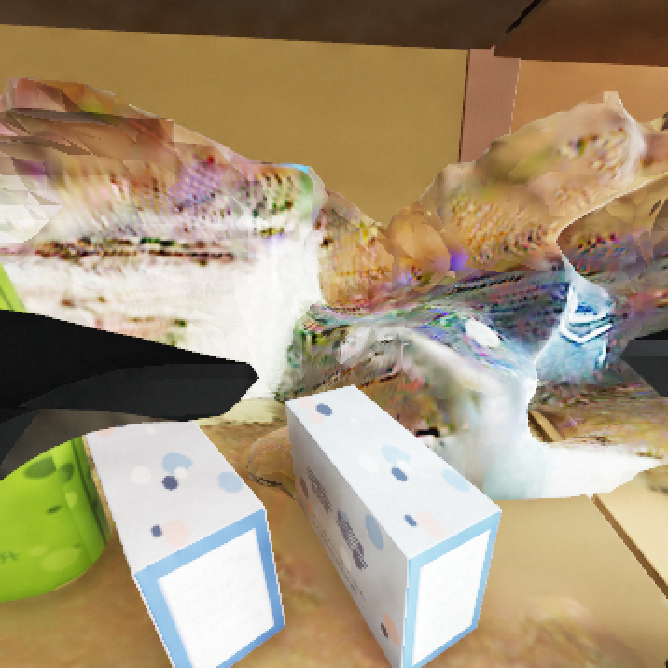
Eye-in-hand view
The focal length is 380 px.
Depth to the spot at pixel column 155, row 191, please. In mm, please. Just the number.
231
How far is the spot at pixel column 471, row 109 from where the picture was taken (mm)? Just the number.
396
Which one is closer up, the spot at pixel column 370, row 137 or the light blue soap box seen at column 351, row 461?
light blue soap box seen at column 351, row 461
